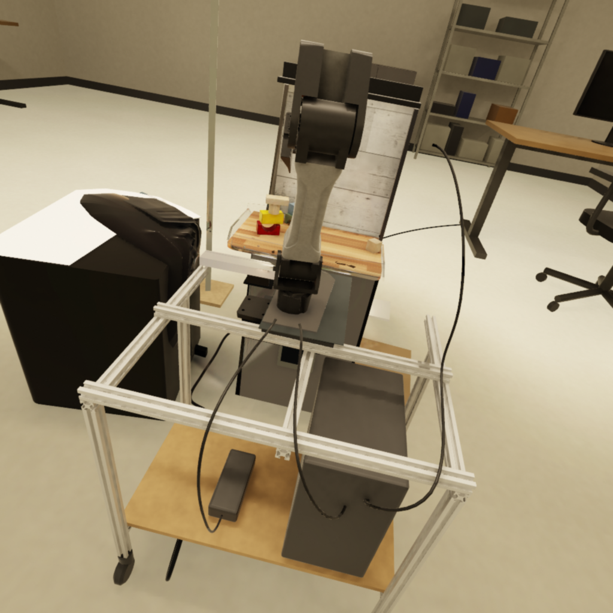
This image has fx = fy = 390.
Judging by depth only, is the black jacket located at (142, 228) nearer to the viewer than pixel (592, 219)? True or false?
true

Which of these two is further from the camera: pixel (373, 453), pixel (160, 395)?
It would be pixel (160, 395).

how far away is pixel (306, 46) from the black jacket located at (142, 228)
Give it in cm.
Estimated: 71.6 cm.

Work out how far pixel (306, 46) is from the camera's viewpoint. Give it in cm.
47.2 cm or so.

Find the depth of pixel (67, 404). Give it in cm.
That's 114.2 cm.

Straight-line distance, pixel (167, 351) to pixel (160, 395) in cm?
Around 14.2 cm.

